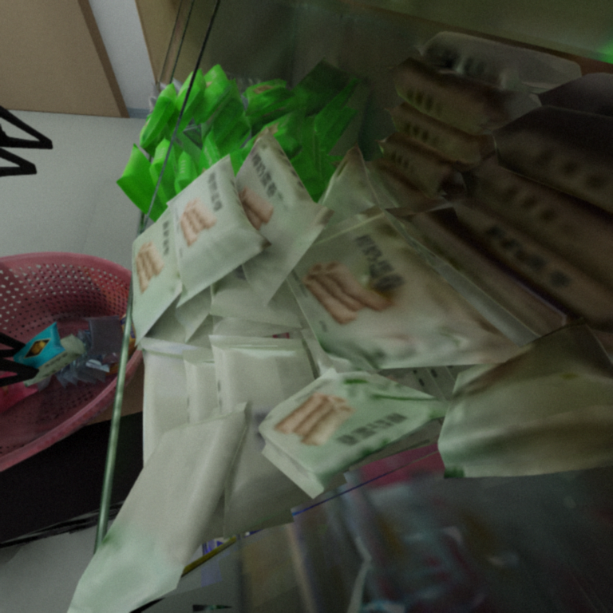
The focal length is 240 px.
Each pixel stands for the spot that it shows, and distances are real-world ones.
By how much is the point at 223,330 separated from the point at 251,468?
94 mm

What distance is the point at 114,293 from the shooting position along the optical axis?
51.8 centimetres

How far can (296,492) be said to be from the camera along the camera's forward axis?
107 mm

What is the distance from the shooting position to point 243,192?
0.480ft

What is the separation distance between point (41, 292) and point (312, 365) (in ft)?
2.138

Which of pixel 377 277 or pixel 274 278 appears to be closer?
pixel 377 277

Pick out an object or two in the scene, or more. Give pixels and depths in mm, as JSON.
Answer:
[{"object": "green snack packet", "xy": [166, 104], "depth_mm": 216}, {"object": "teal wafer packet", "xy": [37, 357], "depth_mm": 324}]

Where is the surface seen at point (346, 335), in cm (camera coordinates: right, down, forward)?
(1.9, 1.4, 11.2)

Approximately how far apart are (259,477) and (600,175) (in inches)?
6.08

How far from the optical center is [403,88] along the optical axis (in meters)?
0.136

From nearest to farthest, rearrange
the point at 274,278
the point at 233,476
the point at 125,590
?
the point at 125,590 → the point at 233,476 → the point at 274,278

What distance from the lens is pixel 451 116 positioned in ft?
0.375

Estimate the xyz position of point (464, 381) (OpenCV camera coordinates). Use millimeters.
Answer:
(62, 29, 93)

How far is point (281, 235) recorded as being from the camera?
0.119 metres

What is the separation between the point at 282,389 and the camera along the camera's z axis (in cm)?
12.6

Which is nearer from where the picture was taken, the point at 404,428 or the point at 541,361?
the point at 541,361

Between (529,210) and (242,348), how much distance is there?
0.463 ft

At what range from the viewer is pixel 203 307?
0.499 ft
